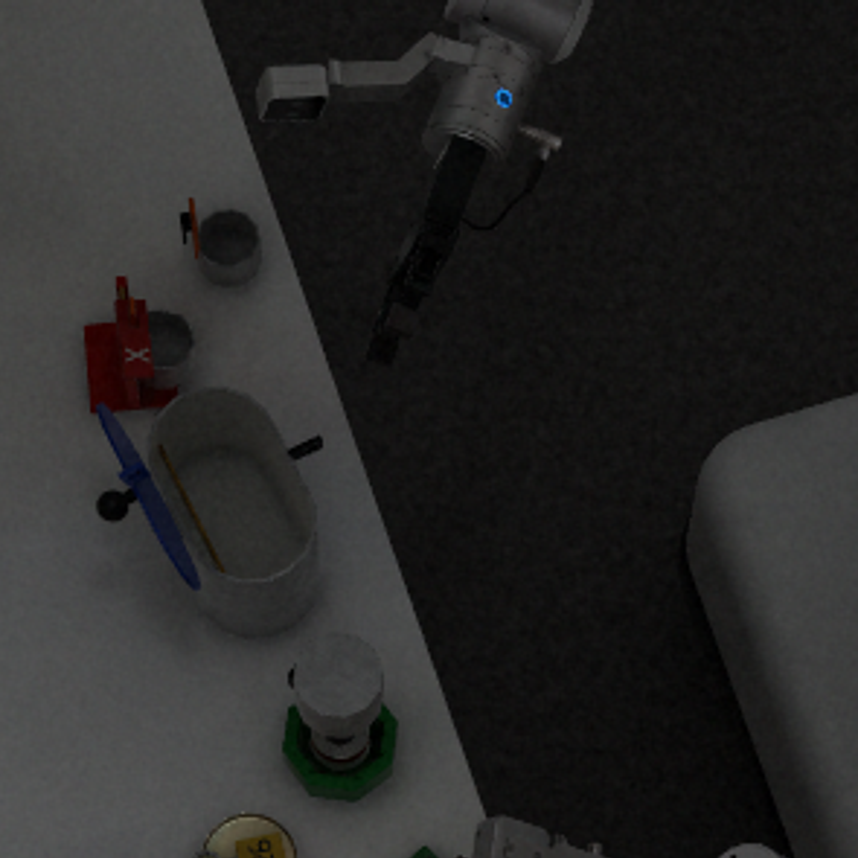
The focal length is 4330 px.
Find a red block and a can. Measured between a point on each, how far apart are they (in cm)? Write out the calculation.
Red block: at (141, 362), depth ≈ 303.2 cm
Can: at (239, 562), depth ≈ 306.6 cm
Difference across the image ≈ 15.8 cm
Depth difference = 306.6 - 303.2 = 3.4 cm
Distance = √(difference across the image² + depth difference²) = √(15.8² + 3.4²) = 16.2 cm
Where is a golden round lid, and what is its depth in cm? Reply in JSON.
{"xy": [242, 827], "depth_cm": 300.4}
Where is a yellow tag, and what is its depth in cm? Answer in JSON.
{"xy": [269, 850], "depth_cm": 298.8}
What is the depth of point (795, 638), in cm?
349.9
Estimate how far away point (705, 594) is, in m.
3.67
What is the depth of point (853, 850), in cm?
344.1
